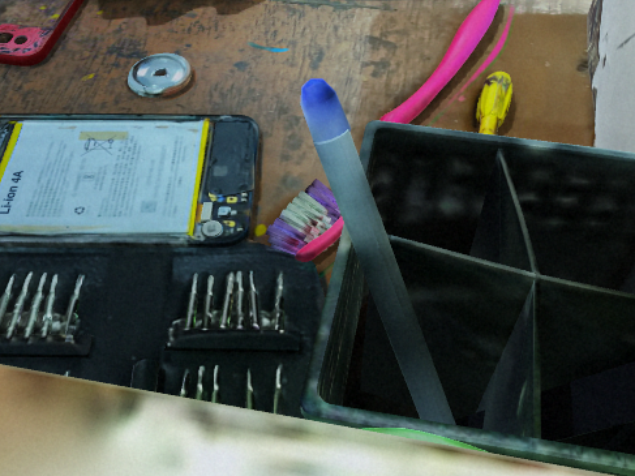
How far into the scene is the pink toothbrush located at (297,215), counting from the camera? Looks like 28.0 centimeters.
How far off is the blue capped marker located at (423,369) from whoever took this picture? About 18.3 centimeters from the camera.
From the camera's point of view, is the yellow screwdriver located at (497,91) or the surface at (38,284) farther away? Farther: the yellow screwdriver located at (497,91)
